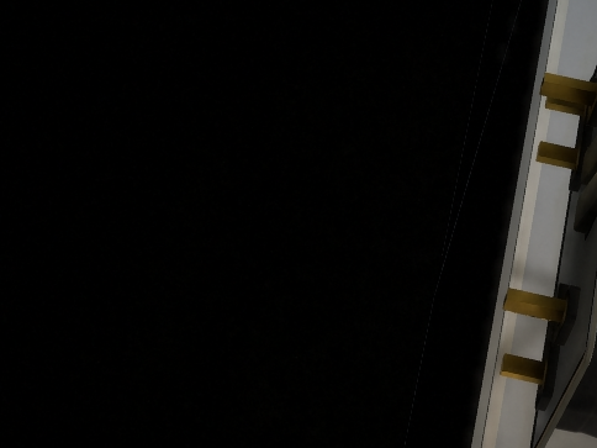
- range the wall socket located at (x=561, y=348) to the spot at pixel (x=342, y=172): 1.32 m.
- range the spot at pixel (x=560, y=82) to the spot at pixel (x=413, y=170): 1.29 m.
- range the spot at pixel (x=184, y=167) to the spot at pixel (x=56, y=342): 0.26 m.
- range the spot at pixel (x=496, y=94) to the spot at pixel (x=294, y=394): 0.55 m.
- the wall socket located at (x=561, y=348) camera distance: 0.47 m.
